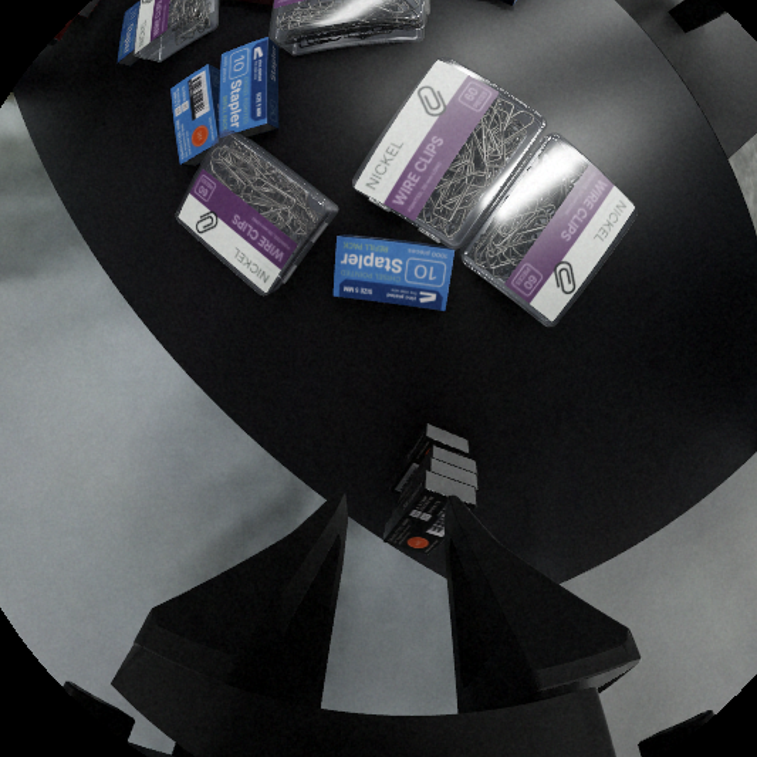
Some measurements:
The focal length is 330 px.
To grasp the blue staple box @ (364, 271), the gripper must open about 2.8 cm.
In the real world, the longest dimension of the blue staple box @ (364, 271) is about 5.0 cm.
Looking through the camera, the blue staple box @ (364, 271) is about 13.7 cm away.
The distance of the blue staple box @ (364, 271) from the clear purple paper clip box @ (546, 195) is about 8.2 cm.
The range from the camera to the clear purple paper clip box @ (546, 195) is 10.5 cm.
